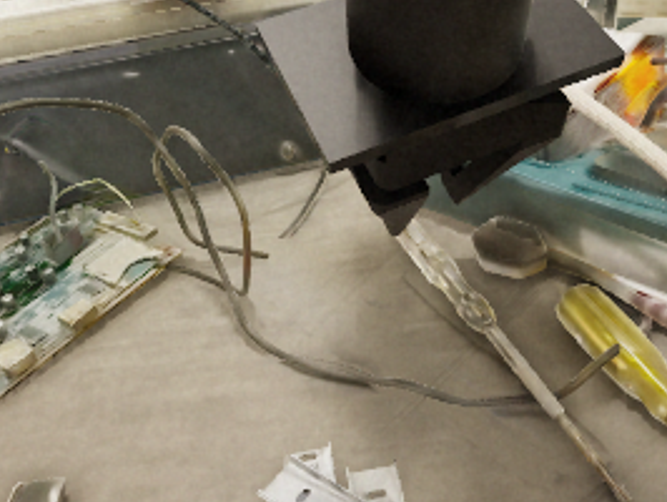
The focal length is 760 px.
(1) Checking: how far is the green circuit board at (8,325) from my camera right now, in millimeters? Tell me briefly.
Solution: Approximately 347 millimeters.
(2) How far away from the viewer does the surface at (658,483) sit, in millimeters? Answer in a sentence.
Solution: That's 242 millimeters.
(3) Compute the depth of the surface at (159,89) in camera coordinates. Measure in millimeters. Tell me briefly.
Solution: Looks like 401 millimeters.
